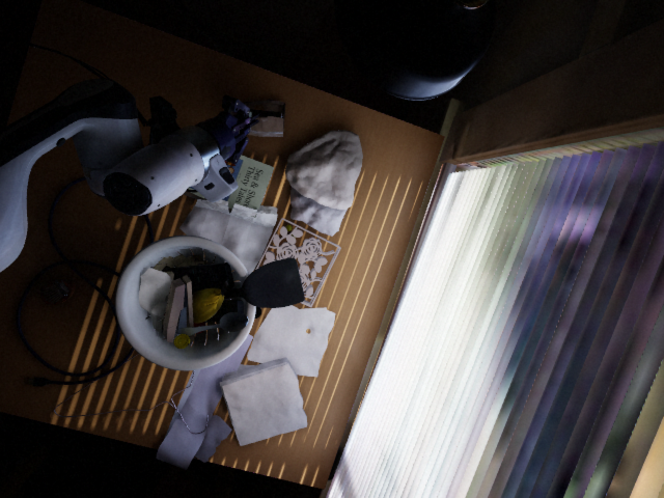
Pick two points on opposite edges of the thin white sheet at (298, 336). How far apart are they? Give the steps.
True size ≈ 16.1 cm
Endpoints: (260, 325), (326, 345)
Apparent size = √((326 - 260)² + (345 - 325)²) = 69 px
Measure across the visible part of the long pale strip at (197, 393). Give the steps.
True size ≈ 8.2 cm
Endpoints: (185, 388), (217, 403)
Apparent size = √((217 - 185)² + (403 - 388)²) = 35 px
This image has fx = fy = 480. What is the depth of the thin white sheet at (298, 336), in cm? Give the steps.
Depth = focal length · true size / apparent size = 480 · 16.1 / 69 = 112.0 cm
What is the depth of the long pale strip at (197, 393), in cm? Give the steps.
Depth = focal length · true size / apparent size = 480 · 8.2 / 35 = 112.5 cm
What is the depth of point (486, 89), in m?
1.04
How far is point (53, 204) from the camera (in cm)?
101.4
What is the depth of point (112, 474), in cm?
184.2
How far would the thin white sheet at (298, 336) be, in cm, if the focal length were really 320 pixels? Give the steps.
Depth = focal length · true size / apparent size = 320 · 16.1 / 69 = 74.7 cm
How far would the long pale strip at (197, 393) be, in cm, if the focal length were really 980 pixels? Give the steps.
Depth = focal length · true size / apparent size = 980 · 8.2 / 35 = 229.6 cm
